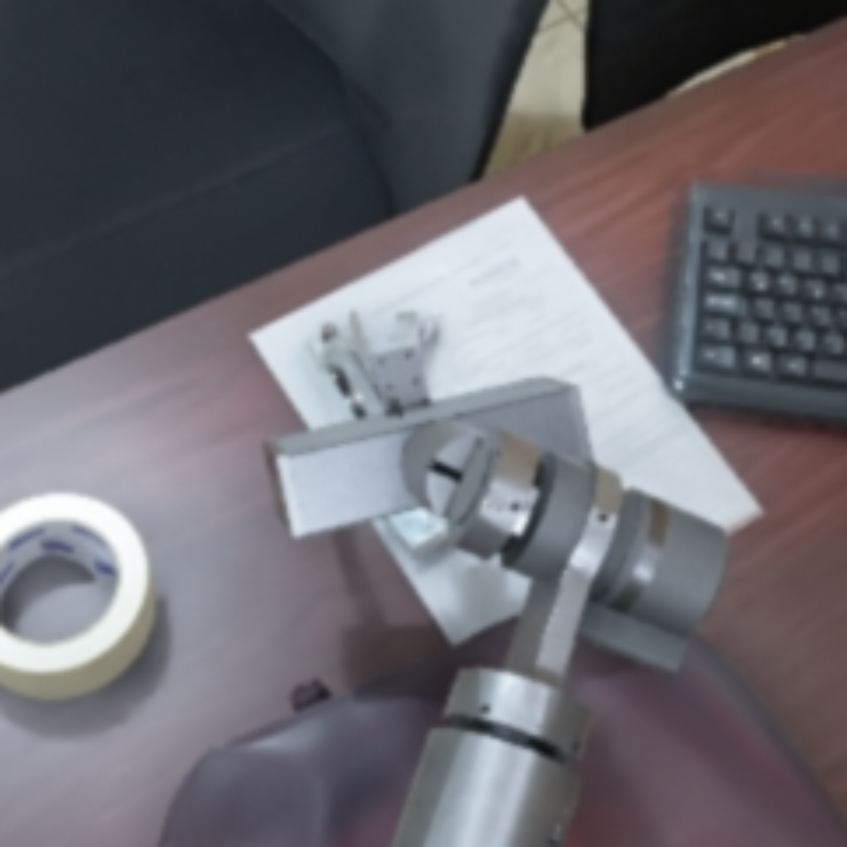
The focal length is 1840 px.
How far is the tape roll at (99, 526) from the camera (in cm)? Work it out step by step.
Physical size ≈ 11.7 cm
Edges: (13, 507), (102, 685)
Size in the image = √((102 − 13)² + (685 − 507)²) = 199 px
Distance = focal length × physical size ÷ size in the image = 1840 × 11.7 ÷ 199 = 108.2 cm
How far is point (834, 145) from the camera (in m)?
1.356
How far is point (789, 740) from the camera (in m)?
1.065
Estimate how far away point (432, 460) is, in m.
0.875
